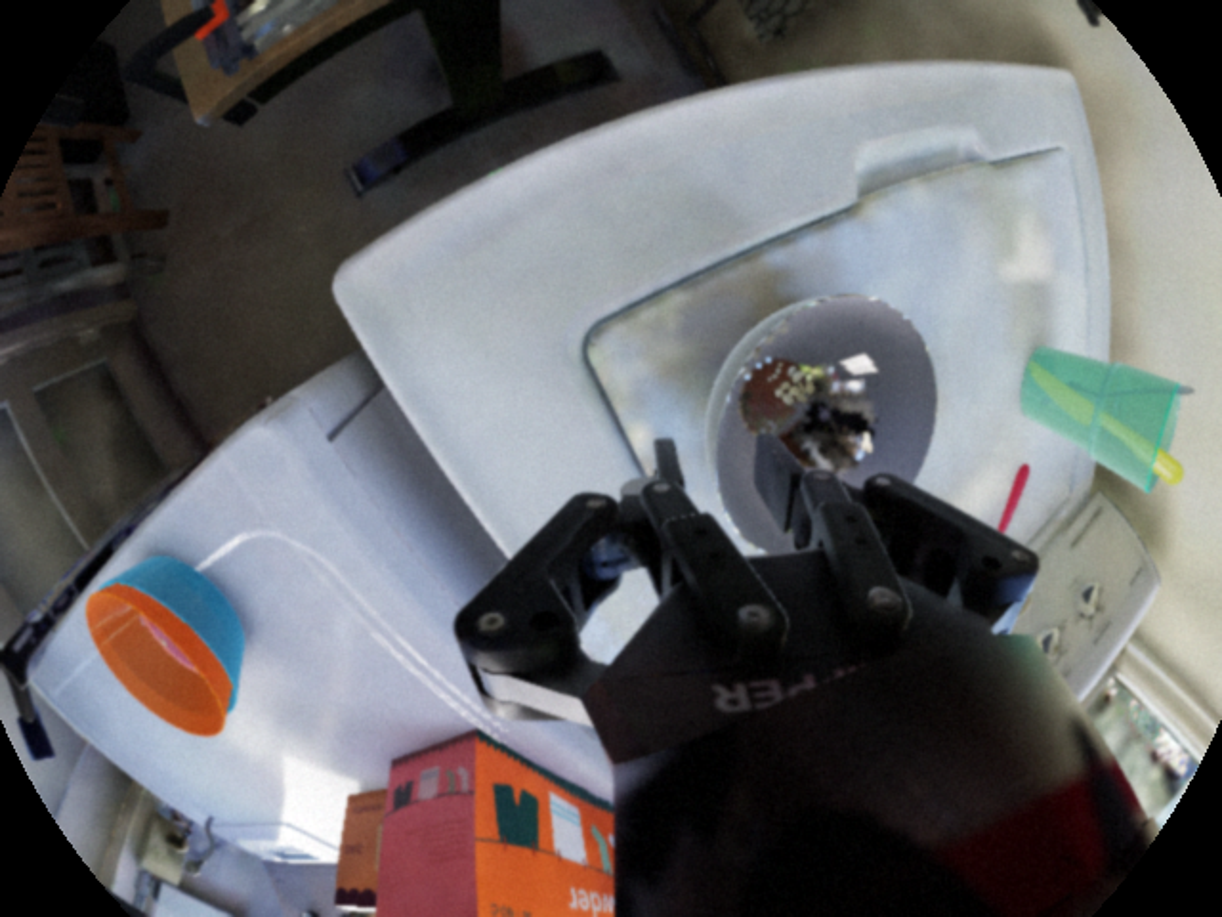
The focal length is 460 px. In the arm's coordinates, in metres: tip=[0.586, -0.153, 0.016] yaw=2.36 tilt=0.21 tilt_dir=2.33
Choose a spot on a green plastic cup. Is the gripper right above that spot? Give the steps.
Green plastic cup: at (1110, 398)
Where the gripper would land: (663, 409)
Offset right in the image ≈ 0.318 m
Offset up in the image ≈ 0.014 m
Image right, in the arm's axes = (cos(yaw), sin(yaw)) = (cos(2.36), sin(2.36)) = (-0.710, 0.704)
Image up, in the arm's axes = (-sin(yaw), cos(yaw)) = (-0.704, -0.710)
Move = offset right × image right + offset up × image up = 0.318 × (-0.710, 0.704) + 0.014 × (-0.704, -0.710) = (-0.236, 0.214) m
Goal = tip + move = (0.586, -0.153) + (-0.236, 0.214) = (0.350, 0.061) m
Length of the move = √((-0.236)² + 0.214²) = 0.319 m
Lined up (within 0.02 m)? 0.319 ≥ 0.02, so no
